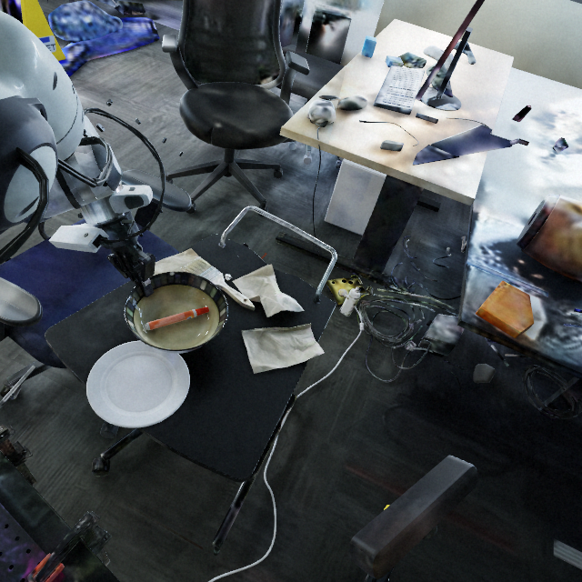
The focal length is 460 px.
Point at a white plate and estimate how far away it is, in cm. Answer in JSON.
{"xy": [163, 378], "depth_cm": 91.3}
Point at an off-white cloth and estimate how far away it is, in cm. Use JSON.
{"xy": [269, 346], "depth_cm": 100.9}
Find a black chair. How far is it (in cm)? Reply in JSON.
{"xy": [231, 45], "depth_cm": 223.5}
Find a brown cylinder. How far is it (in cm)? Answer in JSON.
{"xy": [563, 220], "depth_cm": 145.0}
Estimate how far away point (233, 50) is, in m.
2.248
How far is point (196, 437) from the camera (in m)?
0.849
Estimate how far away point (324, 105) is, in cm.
165.5
